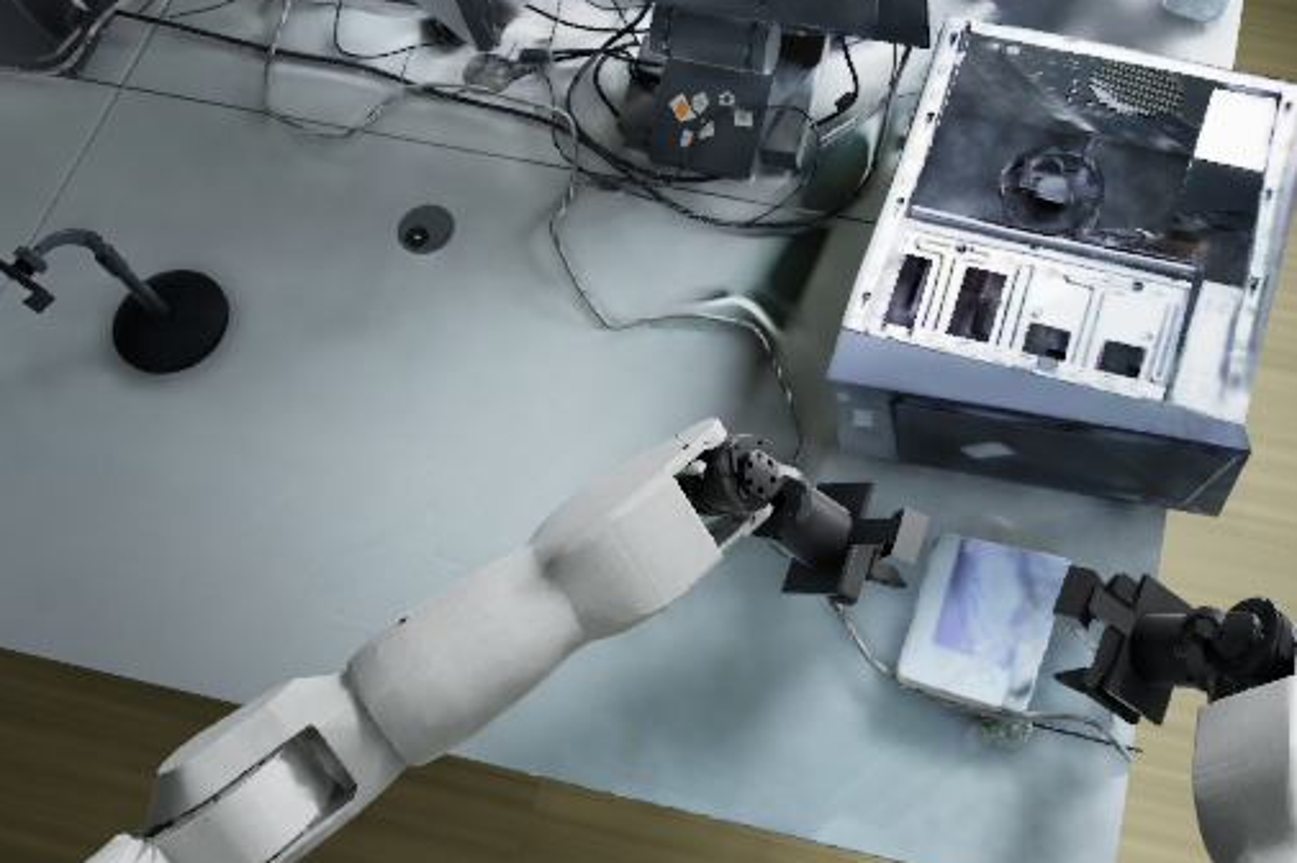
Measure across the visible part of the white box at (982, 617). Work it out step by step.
Physical span ≈ 14.3 cm
Opposite edges: (958, 703), (1004, 544)
Span in pixels = √((1004 - 958)² + (703 - 544)²) = 166 px
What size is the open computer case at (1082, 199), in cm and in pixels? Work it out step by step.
Physical span ≈ 42.8 cm
Opposite edges: (1025, 485), (1113, 46)
Span in pixels = √((1113 - 1025)² + (485 - 46)²) = 448 px
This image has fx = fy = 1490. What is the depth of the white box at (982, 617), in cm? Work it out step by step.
Distance = focal length × physical span / span in pixels = 1490 × 14.3 / 166 = 128.4 cm
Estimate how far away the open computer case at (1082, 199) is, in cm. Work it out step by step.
Distance = focal length × physical span / span in pixels = 1490 × 42.8 / 448 = 142.3 cm
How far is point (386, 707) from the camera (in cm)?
107.3
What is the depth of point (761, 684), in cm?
130.3
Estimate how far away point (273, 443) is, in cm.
142.8
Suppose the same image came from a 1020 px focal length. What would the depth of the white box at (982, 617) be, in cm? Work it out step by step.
Distance = focal length × physical span / span in pixels = 1020 × 14.3 / 166 = 87.9 cm
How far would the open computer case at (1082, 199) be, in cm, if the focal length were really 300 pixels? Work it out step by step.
Distance = focal length × physical span / span in pixels = 300 × 42.8 / 448 = 28.7 cm
